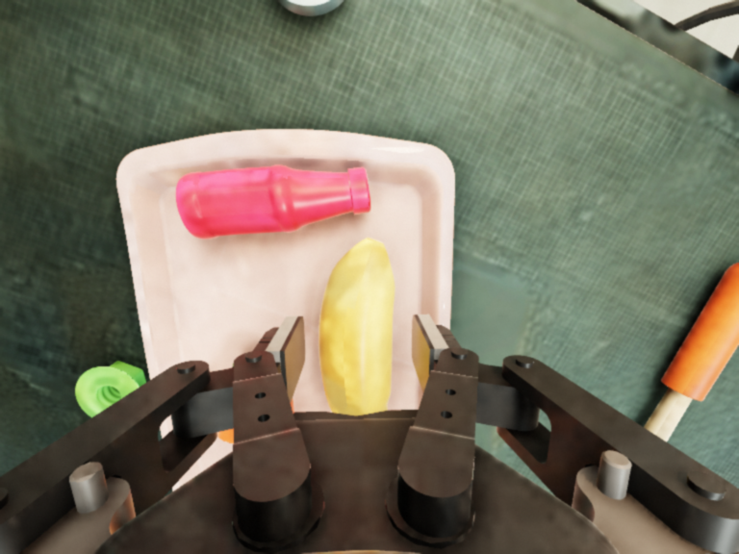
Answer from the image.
Getting the TCP in line with pixel (675,30) takes 14.5 centimetres right and 13.3 centimetres up.
The lateral shift required before the jaws line up with the toy stick at (710,351) is 18.0 centimetres right.
To line up with pixel (667,317), the gripper must shift right.
The arm brings its fingertips to pixel (209,128) by translating the gripper 6.8 centimetres left, 9.0 centimetres up and 3.5 centimetres forward.
Depth-wise, along the approach, the toy stick at (710,351) lies in front of the fingers by 2.0 centimetres.
To face the toy stick at (710,351) head-on, the arm should shift in its camera frame down.
The along-axis distance from the fingertips to pixel (667,317) works out to 3.8 centimetres.
